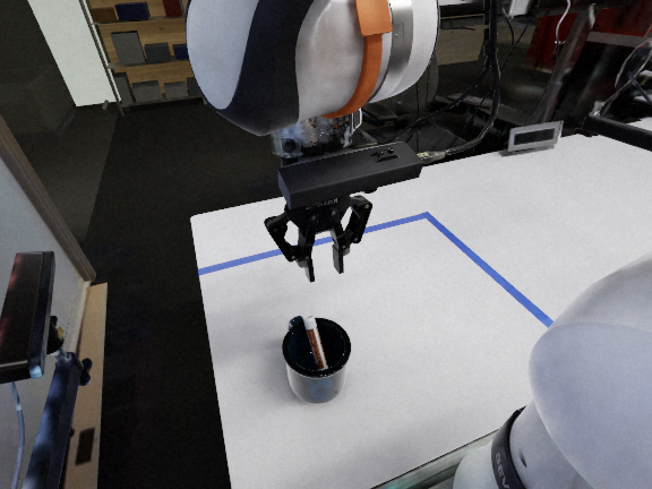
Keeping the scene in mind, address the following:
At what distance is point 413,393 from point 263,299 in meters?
0.336

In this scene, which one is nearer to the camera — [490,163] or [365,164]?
[365,164]

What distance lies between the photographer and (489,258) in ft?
2.646

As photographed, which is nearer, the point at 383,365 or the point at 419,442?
the point at 419,442

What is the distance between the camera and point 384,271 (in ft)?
2.525

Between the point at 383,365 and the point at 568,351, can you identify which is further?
the point at 383,365

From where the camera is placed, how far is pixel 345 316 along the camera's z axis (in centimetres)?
66.8

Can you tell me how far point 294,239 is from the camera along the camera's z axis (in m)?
0.857

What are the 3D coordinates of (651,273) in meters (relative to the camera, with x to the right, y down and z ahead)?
(0.139, 0.012, 0.153)

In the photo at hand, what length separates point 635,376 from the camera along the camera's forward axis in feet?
0.411

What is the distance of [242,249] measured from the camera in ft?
2.701

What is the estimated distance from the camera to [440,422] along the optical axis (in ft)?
1.693

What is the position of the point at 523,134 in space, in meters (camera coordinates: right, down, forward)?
(0.670, -0.378, 1.191)

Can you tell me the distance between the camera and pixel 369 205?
42.6cm

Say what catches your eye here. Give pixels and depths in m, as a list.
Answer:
- brown marker [318,345]: 0.524 m

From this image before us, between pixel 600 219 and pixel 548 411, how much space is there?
1.005 m

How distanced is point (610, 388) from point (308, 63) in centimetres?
20.1

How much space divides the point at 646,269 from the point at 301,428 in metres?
0.471
